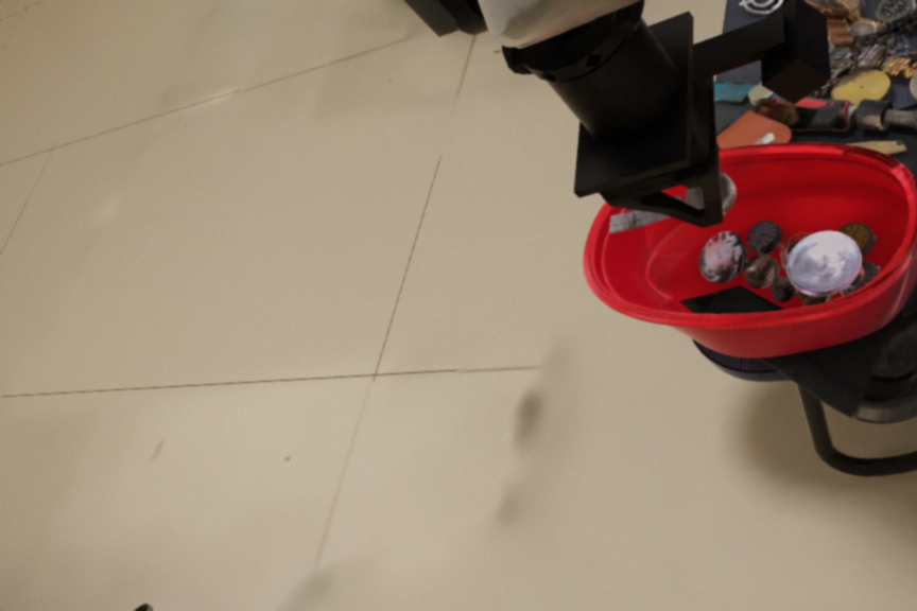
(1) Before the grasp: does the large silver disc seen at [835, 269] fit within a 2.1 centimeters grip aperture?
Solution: no
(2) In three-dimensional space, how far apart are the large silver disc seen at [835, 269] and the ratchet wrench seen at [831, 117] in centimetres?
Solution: That's roughly 12.9 centimeters.
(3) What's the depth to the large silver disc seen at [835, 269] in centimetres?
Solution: Looks like 60.5 centimeters.
